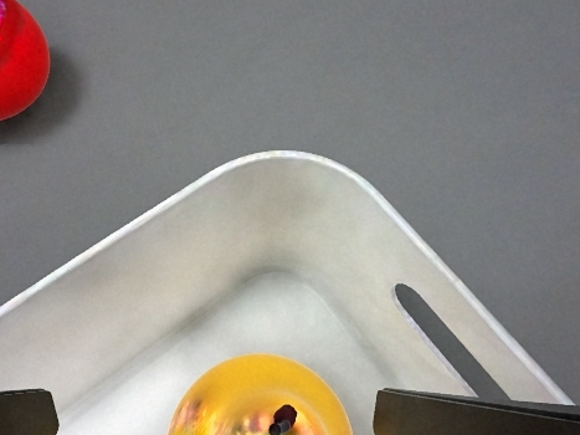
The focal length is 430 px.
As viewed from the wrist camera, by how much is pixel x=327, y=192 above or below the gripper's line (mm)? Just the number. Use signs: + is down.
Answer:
-26
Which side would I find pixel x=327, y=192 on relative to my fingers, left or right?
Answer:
right
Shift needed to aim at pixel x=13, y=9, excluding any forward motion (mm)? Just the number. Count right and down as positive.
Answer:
-121, -91
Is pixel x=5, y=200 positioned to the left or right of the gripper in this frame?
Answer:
left
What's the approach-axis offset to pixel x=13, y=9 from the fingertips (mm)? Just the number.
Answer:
179
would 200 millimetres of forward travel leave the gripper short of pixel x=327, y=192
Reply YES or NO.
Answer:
NO.
